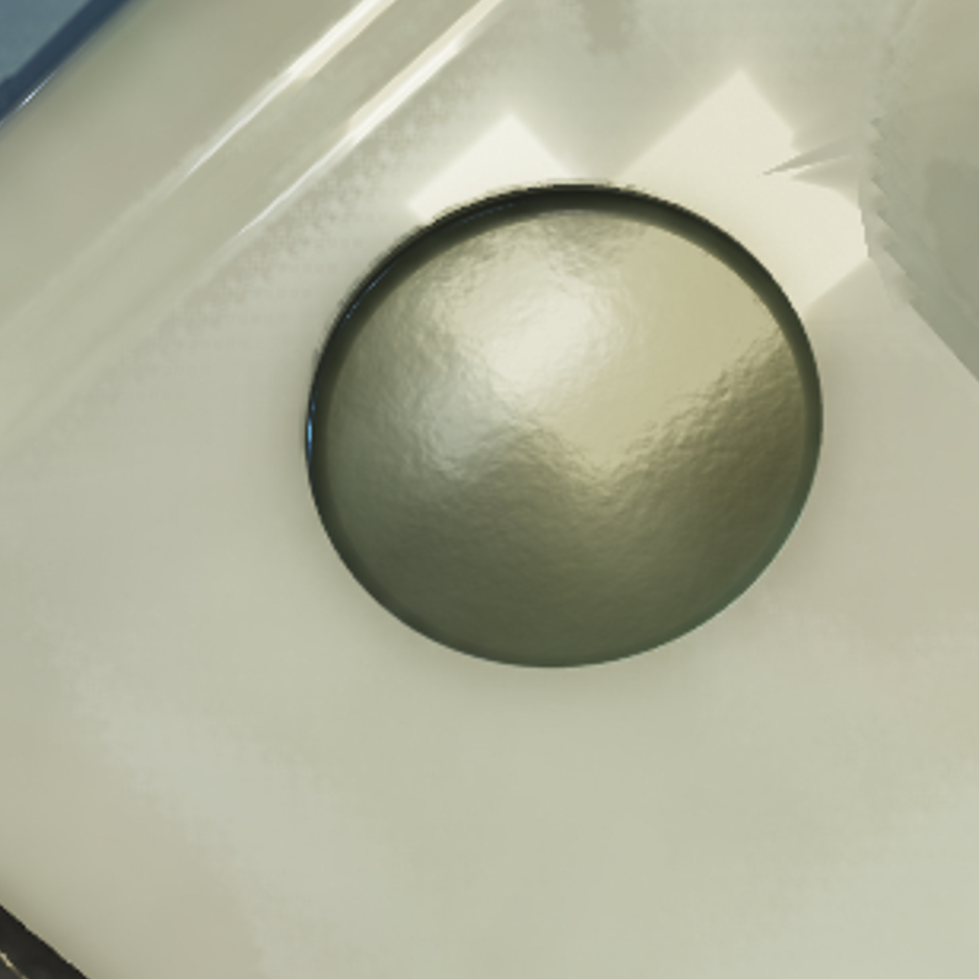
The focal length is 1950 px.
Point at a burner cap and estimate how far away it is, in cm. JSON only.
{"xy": [481, 408], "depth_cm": 24.4}
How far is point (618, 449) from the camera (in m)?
0.247
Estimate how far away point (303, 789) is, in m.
0.268
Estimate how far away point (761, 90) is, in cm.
23.7
